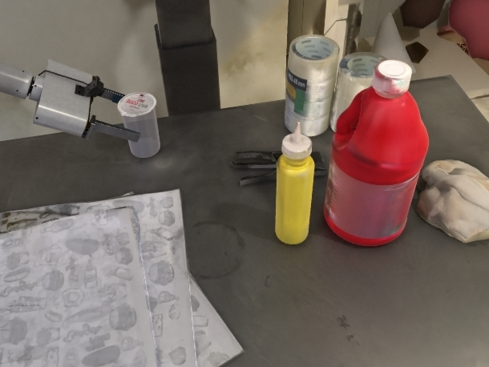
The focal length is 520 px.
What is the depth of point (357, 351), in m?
0.72
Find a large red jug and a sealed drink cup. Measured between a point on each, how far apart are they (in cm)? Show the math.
Large red jug: at (377, 194), depth ≈ 75.7 cm
Sealed drink cup: at (141, 117), depth ≈ 97.9 cm
Difference across the image ≈ 38.5 cm
Depth difference = 97.9 - 75.7 = 22.2 cm
Distance = sqrt(difference across the image^2 + depth difference^2) = sqrt(38.5^2 + 22.2^2) = 44.4 cm
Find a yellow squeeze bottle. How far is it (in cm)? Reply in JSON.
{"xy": [291, 185], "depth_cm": 76.7}
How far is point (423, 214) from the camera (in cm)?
87.4
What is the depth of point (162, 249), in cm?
87.6
